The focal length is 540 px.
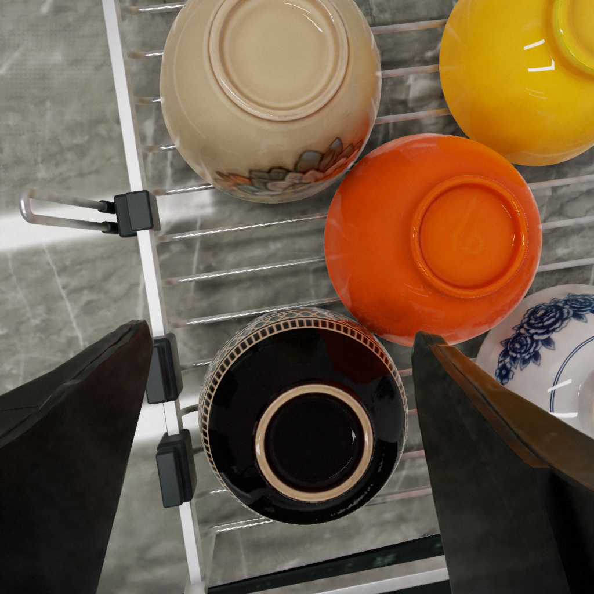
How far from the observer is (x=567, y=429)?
0.090 m

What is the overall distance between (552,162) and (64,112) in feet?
0.927

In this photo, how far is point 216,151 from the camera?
250 millimetres

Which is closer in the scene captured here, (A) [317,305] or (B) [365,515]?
(A) [317,305]

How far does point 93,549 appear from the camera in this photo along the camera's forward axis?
4.52 inches

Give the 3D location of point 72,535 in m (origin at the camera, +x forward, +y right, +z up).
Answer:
(0.104, -0.043, -0.046)

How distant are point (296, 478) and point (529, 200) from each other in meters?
0.170

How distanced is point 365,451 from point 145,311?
164 mm

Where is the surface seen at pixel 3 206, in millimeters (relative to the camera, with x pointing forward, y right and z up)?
(322, -174, 53)

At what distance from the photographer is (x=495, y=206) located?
0.250 meters

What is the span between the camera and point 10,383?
0.329m

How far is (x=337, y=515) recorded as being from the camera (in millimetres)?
263

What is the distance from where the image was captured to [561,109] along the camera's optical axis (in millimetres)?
259

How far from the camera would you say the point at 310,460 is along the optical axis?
0.806 feet

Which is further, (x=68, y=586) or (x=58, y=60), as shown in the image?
(x=58, y=60)

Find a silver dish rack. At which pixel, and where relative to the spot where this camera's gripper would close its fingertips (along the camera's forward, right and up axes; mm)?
(129,223), offset (121, -76, 41)

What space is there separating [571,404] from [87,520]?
0.235 m

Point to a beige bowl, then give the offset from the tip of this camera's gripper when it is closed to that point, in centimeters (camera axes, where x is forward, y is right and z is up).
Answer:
(268, 68), offset (9.1, -0.7, 10.3)

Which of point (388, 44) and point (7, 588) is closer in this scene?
point (7, 588)
